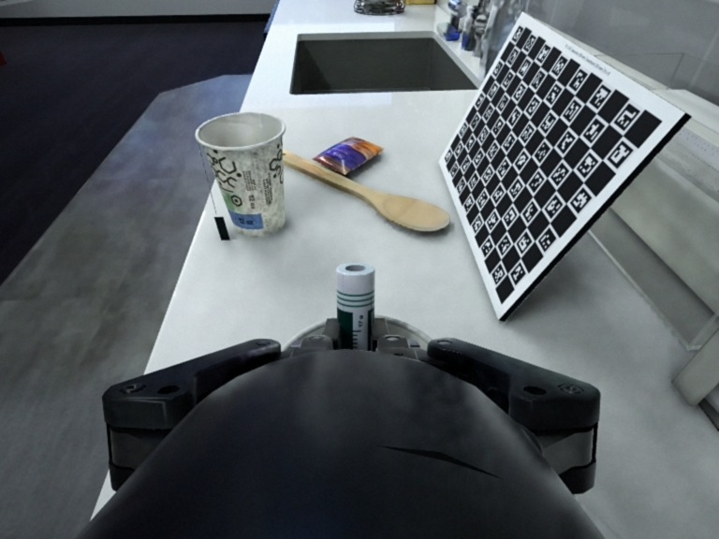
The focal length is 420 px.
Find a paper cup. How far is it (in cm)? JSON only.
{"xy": [256, 167], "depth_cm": 41.3}
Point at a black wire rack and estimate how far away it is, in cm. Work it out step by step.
Pixel: (388, 10)
Endpoints: (353, 7), (404, 7)
Span in the image = 404 - 353 = 51 px
Actual span ≈ 17.9 cm
Depth = focal length * actual span / span in the image = 420 * 17.9 / 51 = 147.4 cm
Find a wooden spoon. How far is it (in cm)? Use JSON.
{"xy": [414, 220], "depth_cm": 48.8}
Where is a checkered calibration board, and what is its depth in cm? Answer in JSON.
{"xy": [551, 107], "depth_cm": 38.3}
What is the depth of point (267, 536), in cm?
2.8
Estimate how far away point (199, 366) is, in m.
0.126
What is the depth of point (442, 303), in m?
0.397
